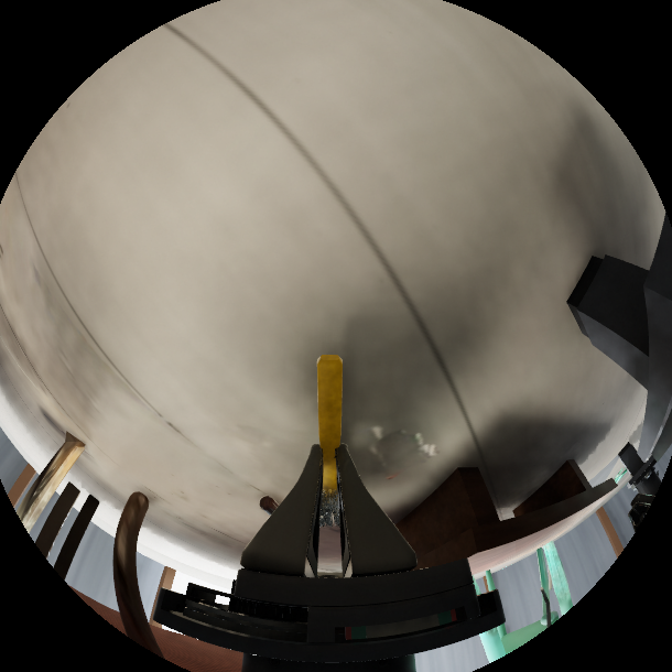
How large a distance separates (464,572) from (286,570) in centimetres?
5.0

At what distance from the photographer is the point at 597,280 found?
0.274ft

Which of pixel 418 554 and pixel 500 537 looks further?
pixel 418 554

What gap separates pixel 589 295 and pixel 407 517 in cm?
25.6

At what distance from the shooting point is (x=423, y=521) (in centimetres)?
17.7

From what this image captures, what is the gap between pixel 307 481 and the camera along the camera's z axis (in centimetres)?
8.7

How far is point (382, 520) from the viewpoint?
65mm

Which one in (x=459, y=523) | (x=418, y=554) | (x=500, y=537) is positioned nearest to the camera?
(x=500, y=537)

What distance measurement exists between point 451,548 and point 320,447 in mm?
111

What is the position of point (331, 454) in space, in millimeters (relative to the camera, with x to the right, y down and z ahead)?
(-2, 61, 117)

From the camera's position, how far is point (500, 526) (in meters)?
0.098

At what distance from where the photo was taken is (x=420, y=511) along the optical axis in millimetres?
189

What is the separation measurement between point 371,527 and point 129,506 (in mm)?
337

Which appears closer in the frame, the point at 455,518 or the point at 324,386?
the point at 324,386

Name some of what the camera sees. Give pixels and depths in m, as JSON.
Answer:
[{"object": "low brown wooden footstool", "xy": [461, 499], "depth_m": 0.147}]

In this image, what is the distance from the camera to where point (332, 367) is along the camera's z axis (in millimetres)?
93

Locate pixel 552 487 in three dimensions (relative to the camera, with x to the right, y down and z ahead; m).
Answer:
(0.301, 0.206, 0.201)

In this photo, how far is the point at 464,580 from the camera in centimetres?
3.7
